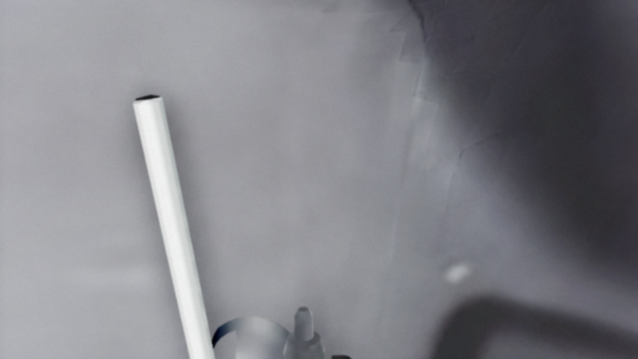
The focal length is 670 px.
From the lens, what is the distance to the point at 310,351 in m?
0.10

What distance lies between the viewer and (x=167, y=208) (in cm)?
10.1

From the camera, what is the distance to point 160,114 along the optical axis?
0.311 ft

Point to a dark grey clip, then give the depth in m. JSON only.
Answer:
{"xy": [300, 342], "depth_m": 0.103}

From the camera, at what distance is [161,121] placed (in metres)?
0.10

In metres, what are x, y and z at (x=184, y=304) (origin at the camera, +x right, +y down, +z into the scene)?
(-0.022, 0.021, 0.110)

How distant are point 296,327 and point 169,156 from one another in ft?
0.11

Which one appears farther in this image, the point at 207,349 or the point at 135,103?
the point at 207,349

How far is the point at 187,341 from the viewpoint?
0.375ft

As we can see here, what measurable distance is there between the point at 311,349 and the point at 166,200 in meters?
0.03

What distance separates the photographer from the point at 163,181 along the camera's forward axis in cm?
9.9

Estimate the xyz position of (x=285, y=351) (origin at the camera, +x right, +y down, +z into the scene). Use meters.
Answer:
(-0.005, 0.027, 0.104)

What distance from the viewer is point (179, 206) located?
0.10 metres

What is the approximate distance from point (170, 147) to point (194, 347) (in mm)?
37

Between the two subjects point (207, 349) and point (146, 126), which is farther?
point (207, 349)

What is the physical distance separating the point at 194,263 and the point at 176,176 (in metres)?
0.02

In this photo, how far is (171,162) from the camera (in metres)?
0.10
